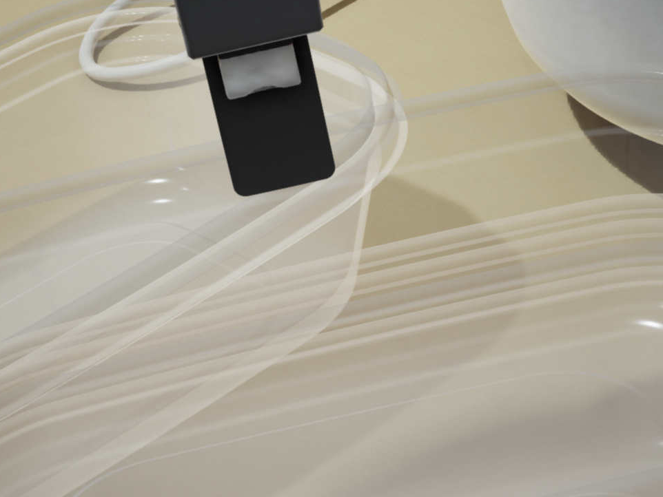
In three-dimensional space, how far apart are the point at (311, 134) and the point at (282, 184)? Use a full sentence.
Taking depth into account, the point at (311, 134) and the point at (282, 184) are 1.3 centimetres apart.

In three-dimensional space, how far apart are the point at (518, 67) and the point at (491, 27)? Use a full sentence.
Taking depth into account, the point at (518, 67) and the point at (491, 27) are 3.0 centimetres apart.

In three-dimensional space, how far apart are the point at (300, 129) and the point at (277, 162)? Use a full sentence.
Taking depth into account, the point at (300, 129) and the point at (277, 162) are 0.9 centimetres apart.

How far is the point at (282, 184) from me, looking through this camera? Use a full sentence.
The point at (282, 184) is at a depth of 56.8 centimetres.

what depth is the point at (518, 67) at
Use a full sentence.
Seen from the camera, the point at (518, 67) lies at a depth of 81.3 centimetres.

i need the depth for the point at (491, 27)
Use a full sentence.
The point at (491, 27) lies at roughly 83.8 centimetres from the camera.

From the camera, how far is the point at (476, 46)? Use a full sentence.
The point at (476, 46) has a depth from the camera of 83.0 centimetres.

